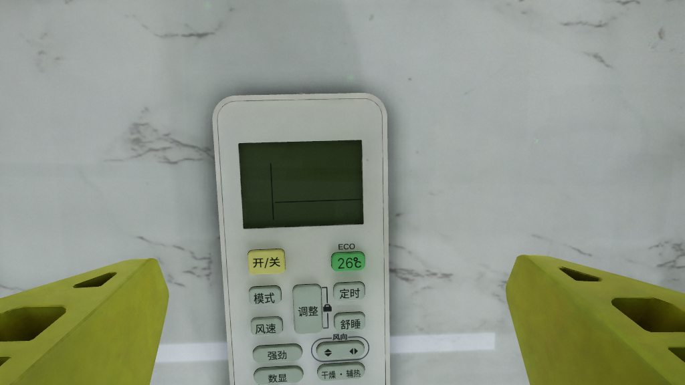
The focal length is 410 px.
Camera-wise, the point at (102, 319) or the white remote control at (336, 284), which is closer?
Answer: the point at (102, 319)
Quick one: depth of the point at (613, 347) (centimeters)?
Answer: about 6.2 cm
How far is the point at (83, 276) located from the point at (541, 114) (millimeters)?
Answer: about 147 mm
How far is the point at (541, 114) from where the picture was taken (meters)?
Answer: about 0.148 m
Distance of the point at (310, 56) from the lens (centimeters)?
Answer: about 14.0 cm
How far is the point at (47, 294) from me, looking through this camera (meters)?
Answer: about 0.072 m
